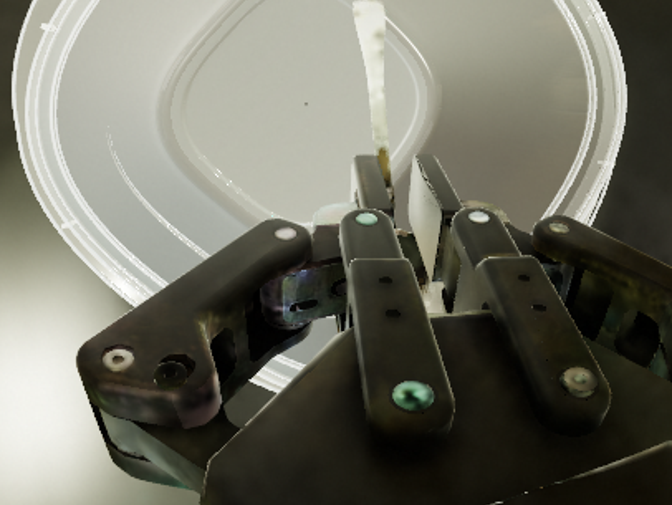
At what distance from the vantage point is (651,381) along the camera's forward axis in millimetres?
86

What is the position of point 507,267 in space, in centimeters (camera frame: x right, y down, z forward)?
(3.2, 0.3, 10.3)

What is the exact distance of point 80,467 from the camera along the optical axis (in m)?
0.235

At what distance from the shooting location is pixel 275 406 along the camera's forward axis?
8.3 centimetres

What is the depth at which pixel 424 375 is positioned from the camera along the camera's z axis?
0.261 ft

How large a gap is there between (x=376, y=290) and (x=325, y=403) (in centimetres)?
2.2

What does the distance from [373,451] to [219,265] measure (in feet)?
0.164

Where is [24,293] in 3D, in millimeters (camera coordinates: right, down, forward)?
(-129, 21, 212)

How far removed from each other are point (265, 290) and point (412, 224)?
0.064 metres

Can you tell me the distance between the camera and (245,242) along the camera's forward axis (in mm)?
116

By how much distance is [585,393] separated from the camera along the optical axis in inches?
2.99

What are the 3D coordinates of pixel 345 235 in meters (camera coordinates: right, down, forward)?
(0.002, -0.004, 0.121)

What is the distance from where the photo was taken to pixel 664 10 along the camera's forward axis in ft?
0.840

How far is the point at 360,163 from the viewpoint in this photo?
0.158 m

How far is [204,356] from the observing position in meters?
0.087
